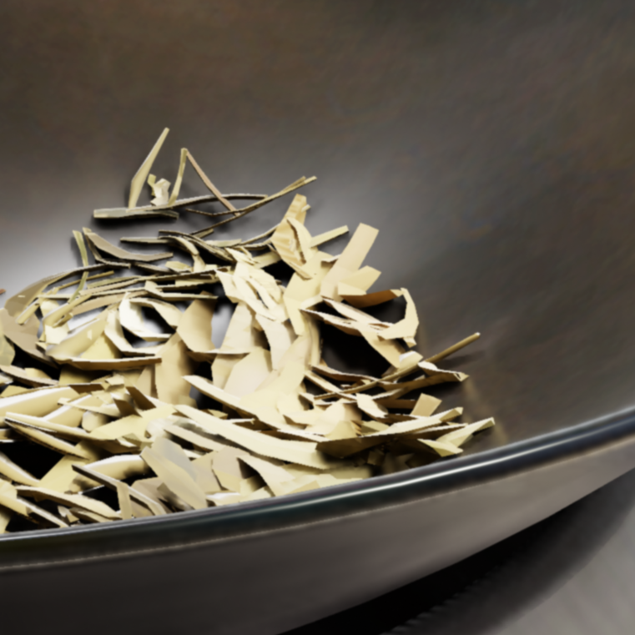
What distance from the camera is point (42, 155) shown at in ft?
1.92

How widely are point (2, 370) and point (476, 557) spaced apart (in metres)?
0.18

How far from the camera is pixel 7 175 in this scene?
0.58 metres

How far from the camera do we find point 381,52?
58.0cm

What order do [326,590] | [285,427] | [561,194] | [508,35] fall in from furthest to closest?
[508,35]
[561,194]
[285,427]
[326,590]

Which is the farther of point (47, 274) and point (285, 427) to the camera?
point (47, 274)

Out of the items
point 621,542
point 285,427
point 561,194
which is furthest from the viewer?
point 561,194

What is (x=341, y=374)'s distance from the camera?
502 millimetres

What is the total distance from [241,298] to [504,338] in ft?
0.25

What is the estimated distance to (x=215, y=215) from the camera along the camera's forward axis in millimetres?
561

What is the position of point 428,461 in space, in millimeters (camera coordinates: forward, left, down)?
(447, -24, 31)

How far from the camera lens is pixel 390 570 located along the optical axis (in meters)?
0.31

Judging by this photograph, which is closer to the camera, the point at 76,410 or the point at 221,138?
the point at 76,410

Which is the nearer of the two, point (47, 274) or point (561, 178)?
point (561, 178)

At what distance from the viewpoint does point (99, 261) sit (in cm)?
55.9

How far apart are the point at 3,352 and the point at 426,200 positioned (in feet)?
0.39

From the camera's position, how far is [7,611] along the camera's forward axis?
10.68 inches

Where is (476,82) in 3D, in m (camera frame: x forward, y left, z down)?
(0.559, -0.043, -0.064)

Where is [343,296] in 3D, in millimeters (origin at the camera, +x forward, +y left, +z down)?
(524, -7, -5)

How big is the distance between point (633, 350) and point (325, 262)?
124 mm

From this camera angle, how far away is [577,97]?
53.4 cm

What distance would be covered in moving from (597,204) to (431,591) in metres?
0.18
